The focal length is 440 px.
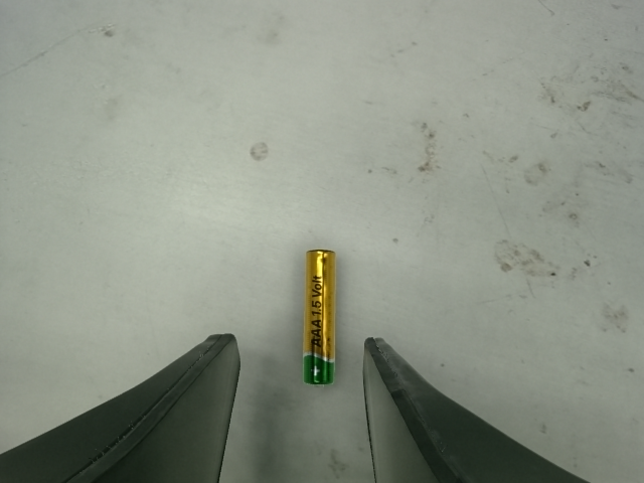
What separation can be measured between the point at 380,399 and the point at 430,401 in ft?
0.059

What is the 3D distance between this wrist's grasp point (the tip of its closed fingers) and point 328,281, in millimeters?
32

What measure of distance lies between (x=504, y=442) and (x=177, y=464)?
53mm

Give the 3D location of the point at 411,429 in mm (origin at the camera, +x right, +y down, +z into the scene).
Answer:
(13, 28, 65)

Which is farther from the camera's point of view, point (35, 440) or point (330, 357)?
point (330, 357)

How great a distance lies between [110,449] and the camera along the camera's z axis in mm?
58

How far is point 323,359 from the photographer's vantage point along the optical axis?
13.9cm

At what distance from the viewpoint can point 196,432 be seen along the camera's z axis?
86 mm

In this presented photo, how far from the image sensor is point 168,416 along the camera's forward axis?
0.070 m

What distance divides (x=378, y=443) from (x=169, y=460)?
4.5cm

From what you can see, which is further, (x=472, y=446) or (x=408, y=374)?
(x=408, y=374)

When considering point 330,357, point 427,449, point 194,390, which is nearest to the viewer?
point 427,449

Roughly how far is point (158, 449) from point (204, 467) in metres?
0.030

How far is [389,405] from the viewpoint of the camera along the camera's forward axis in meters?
0.080

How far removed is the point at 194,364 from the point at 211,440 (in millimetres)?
19

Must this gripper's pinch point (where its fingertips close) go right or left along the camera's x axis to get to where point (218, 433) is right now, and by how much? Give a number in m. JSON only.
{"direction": "left", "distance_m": 0.018}

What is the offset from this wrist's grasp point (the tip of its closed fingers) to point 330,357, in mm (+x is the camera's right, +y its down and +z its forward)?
(9, 13, 25)

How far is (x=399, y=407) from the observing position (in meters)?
0.073

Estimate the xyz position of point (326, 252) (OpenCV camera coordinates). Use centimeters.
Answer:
(0.1, 0.3, 14.6)

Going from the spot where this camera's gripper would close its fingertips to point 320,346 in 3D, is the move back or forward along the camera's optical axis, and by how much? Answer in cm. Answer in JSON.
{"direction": "forward", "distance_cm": 2.4}

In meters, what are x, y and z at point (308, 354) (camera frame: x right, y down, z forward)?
(-0.004, 0.036, 0.141)

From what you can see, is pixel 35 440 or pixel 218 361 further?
pixel 218 361

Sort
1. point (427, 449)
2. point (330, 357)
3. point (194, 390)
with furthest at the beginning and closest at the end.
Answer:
point (330, 357) > point (194, 390) > point (427, 449)

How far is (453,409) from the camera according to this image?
2.79 inches

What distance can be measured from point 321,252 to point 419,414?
80 millimetres

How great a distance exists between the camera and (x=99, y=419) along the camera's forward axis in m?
0.067

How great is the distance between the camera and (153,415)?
69mm
